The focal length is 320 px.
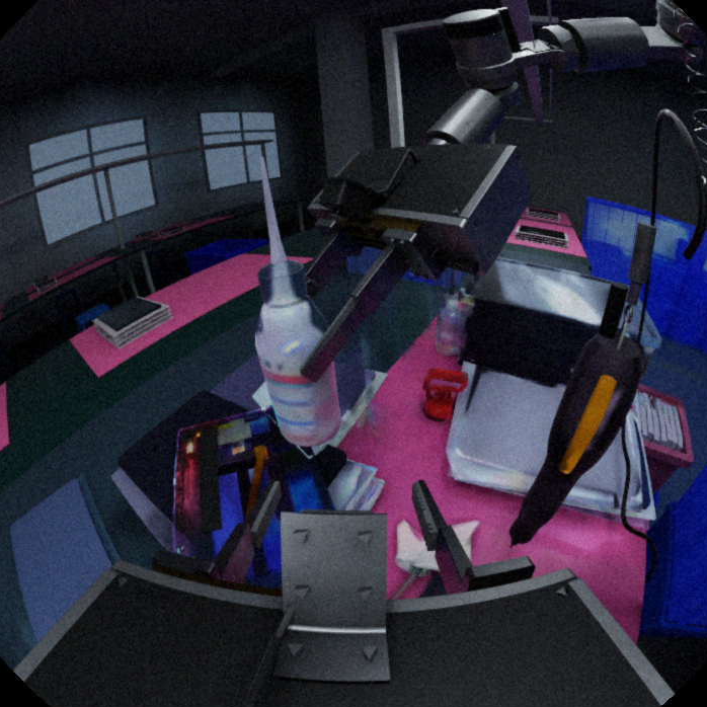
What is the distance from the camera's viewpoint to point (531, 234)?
4.409 ft

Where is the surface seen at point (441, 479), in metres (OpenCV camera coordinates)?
(0.108, 0.157, 0.372)

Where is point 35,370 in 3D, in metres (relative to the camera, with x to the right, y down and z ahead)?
(-1.027, 0.060, 0.690)

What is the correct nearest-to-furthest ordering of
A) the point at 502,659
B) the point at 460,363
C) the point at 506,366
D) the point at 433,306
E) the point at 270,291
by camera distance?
the point at 502,659
the point at 270,291
the point at 506,366
the point at 460,363
the point at 433,306

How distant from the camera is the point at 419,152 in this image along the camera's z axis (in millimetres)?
202

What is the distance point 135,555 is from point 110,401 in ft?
1.282

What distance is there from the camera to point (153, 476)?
30.4cm

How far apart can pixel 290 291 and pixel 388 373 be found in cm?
40.9

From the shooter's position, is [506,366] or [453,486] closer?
[453,486]

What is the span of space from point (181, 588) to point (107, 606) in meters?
0.026

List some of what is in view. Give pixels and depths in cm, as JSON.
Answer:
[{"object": "squeeze bottle", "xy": [291, 401], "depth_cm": 20.8}, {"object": "flat rectangular sheet", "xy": [109, 545], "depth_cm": 28.3}]

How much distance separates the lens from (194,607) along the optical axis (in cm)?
6.7

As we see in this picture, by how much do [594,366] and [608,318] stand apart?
0.026 meters

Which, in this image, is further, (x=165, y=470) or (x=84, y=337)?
(x=84, y=337)

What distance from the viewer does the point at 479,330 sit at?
51.2cm

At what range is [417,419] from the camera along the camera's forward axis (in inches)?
18.34

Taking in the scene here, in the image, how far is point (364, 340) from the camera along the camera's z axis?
26.49 inches

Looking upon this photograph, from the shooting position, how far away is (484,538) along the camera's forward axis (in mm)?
295
